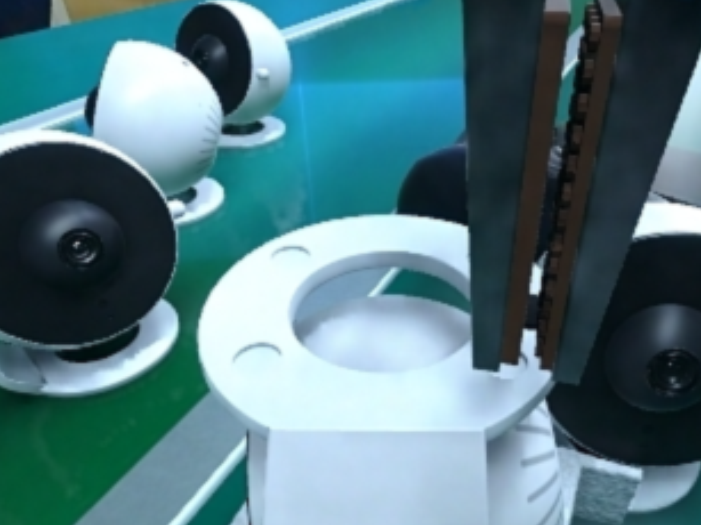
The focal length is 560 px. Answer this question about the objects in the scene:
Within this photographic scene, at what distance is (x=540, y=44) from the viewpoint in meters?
0.06

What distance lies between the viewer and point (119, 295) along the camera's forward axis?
308 millimetres

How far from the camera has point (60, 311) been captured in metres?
0.29

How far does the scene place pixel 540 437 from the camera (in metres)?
0.14

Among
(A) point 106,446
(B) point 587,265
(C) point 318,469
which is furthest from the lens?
(A) point 106,446

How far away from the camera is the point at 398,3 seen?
3.855 ft

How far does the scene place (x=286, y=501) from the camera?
0.344 ft

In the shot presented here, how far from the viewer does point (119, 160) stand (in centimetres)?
30.3

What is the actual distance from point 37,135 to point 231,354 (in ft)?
0.70

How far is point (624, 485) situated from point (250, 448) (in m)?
0.16

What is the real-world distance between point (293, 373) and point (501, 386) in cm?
4.3

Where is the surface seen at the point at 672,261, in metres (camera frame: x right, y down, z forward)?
(0.119, 0.000, 0.191)

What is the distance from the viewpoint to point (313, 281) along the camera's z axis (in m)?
0.15

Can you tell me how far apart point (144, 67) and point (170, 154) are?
0.188 feet

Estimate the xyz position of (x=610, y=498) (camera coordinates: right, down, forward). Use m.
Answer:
(0.110, 0.099, 0.215)

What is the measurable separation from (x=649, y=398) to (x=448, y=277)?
108 mm

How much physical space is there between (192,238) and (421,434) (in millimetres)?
370

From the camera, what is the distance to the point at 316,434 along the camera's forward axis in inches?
4.17

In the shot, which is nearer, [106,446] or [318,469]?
[318,469]

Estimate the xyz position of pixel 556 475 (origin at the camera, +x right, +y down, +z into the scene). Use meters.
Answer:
(0.056, 0.058, 0.141)

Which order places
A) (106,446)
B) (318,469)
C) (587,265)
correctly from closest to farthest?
(587,265) → (318,469) → (106,446)

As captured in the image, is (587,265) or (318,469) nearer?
(587,265)
